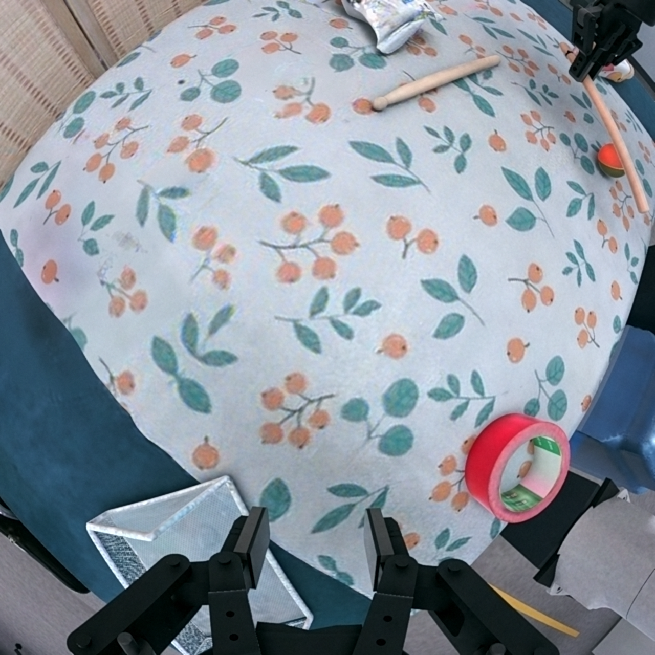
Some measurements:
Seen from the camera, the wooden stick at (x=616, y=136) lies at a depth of 22.0 centimetres.
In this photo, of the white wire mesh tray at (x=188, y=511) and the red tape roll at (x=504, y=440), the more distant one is the red tape roll.
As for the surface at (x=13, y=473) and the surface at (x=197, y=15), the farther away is the surface at (x=197, y=15).
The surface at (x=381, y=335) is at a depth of 27.3 centimetres.
